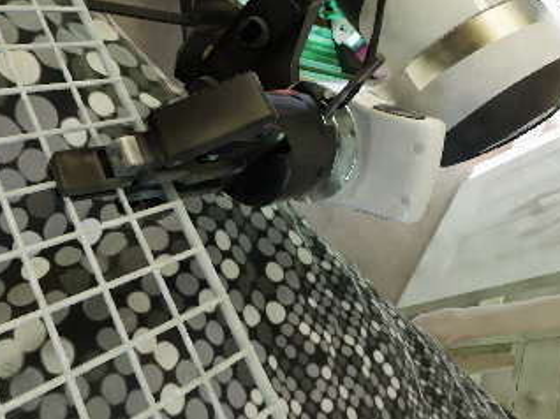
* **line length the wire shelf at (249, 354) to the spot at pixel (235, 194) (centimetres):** 11
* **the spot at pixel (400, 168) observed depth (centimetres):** 28
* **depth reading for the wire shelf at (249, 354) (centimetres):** 22
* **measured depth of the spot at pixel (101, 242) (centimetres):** 41
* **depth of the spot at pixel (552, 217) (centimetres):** 144
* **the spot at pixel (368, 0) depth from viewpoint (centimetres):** 32
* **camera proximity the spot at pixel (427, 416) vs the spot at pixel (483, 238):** spot at pixel (427, 416)
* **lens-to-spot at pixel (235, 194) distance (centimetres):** 29
